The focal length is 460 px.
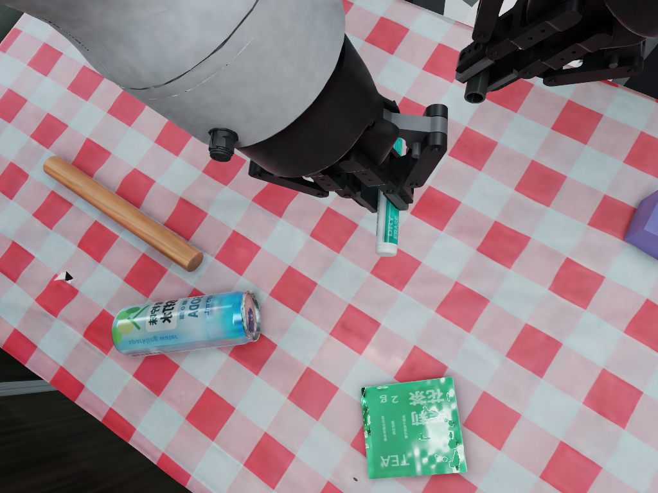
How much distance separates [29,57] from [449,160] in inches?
23.68

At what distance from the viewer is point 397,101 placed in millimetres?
548

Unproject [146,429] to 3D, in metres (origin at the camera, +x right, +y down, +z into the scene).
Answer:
(-0.201, 0.201, 0.507)

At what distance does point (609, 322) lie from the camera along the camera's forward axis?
0.456 meters

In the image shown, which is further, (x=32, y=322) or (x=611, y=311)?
(x=32, y=322)

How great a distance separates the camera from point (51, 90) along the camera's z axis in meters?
0.633

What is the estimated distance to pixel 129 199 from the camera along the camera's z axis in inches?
22.60

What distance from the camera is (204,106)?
0.163 m

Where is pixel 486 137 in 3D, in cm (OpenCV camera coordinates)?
(17.7, -12.3, 52.0)

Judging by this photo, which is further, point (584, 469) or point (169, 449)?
point (169, 449)

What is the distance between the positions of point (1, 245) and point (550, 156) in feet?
2.206

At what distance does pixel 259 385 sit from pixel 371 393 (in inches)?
4.79

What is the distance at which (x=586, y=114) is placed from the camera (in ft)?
1.667

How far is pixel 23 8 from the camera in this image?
127 millimetres

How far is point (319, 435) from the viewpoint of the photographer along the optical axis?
47.8 centimetres

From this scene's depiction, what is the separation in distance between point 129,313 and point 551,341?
17.07 inches

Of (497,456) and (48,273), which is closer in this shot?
(497,456)
